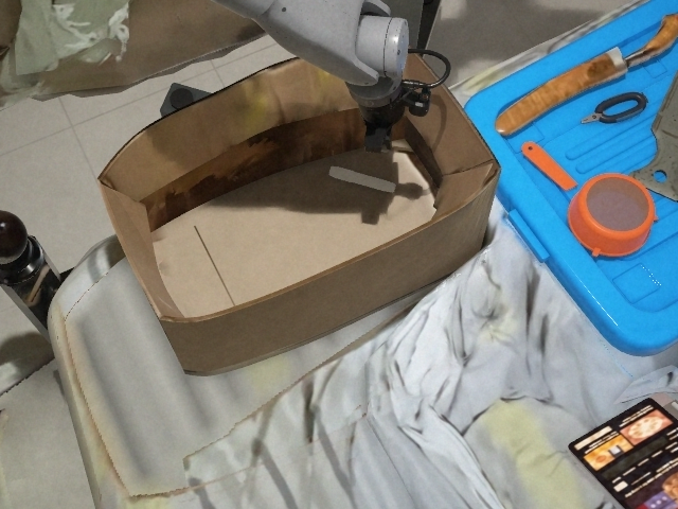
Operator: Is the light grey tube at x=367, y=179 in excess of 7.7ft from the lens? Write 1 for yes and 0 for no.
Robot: 0
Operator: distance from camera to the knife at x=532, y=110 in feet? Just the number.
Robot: 5.2
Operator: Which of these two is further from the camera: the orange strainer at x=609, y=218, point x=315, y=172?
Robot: point x=315, y=172
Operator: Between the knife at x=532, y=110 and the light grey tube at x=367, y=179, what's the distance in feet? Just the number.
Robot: 1.0
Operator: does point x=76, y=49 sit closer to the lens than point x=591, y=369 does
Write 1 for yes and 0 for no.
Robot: 0
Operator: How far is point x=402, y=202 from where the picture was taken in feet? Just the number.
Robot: 5.5
